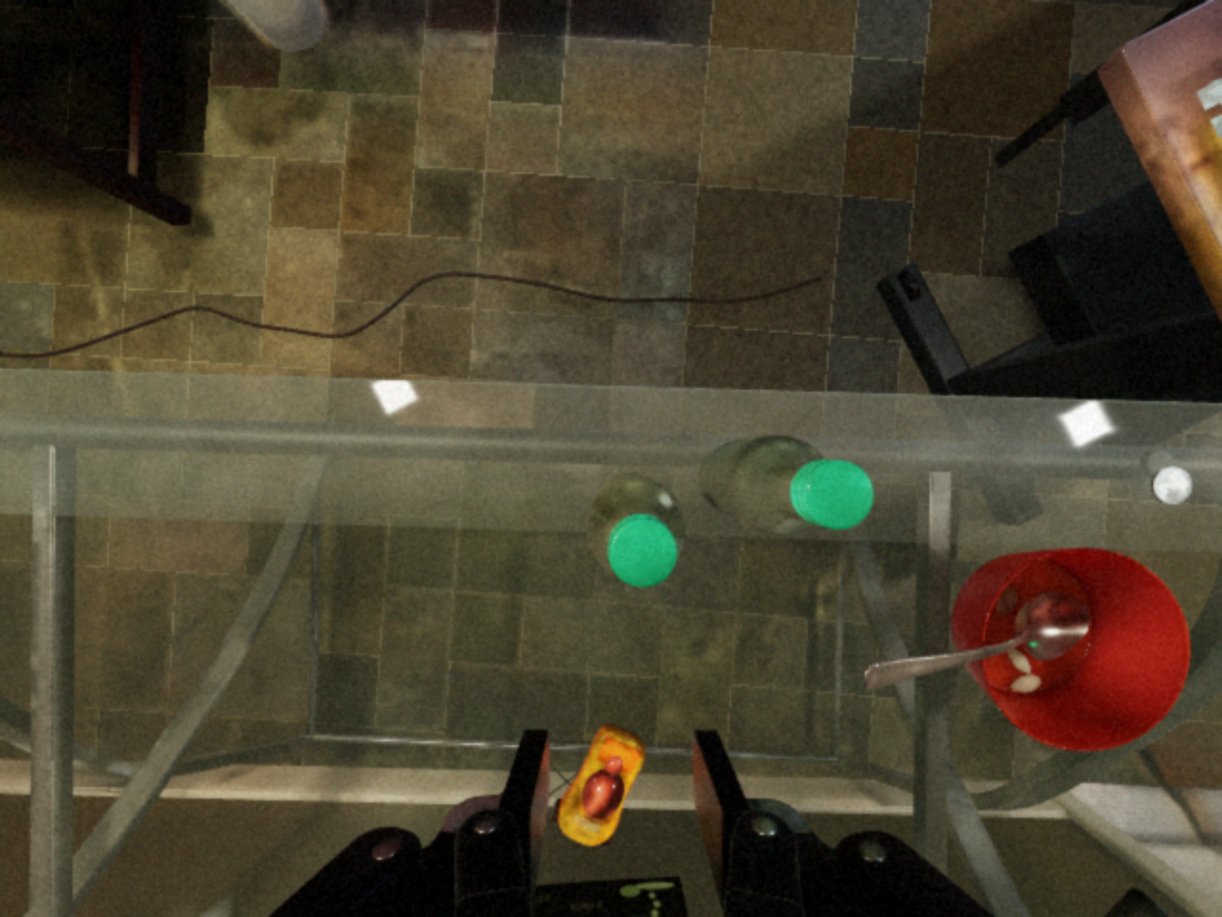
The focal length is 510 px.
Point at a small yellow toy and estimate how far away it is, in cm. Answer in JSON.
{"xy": [600, 818], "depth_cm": 32.2}
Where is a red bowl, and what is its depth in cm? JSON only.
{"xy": [1131, 646], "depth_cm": 31.9}
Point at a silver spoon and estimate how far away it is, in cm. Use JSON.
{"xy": [1062, 629], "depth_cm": 33.9}
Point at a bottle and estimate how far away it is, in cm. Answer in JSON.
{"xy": [629, 522], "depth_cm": 18.3}
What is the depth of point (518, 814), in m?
0.110
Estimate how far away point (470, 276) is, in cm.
109.3
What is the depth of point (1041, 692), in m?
0.339
